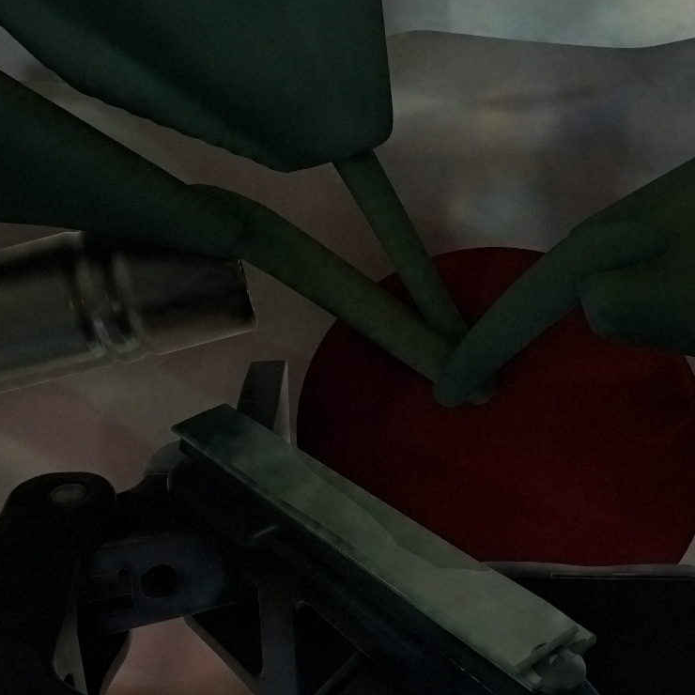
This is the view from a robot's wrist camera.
Q: Hey, which is nearer the camera, the surface at (529, 115) or the surface at (646, 667)?
A: The surface at (646, 667).
Q: Hey, which is nearer the camera, the surface at (346, 248) or the surface at (375, 687)?
A: The surface at (375, 687).
Q: Hey, which is nearer the camera, the surface at (558, 160) or the surface at (142, 289)?
A: The surface at (142, 289).
Q: Looking at this photo, what's the depth of the surface at (392, 444)?
A: 13.2 cm.
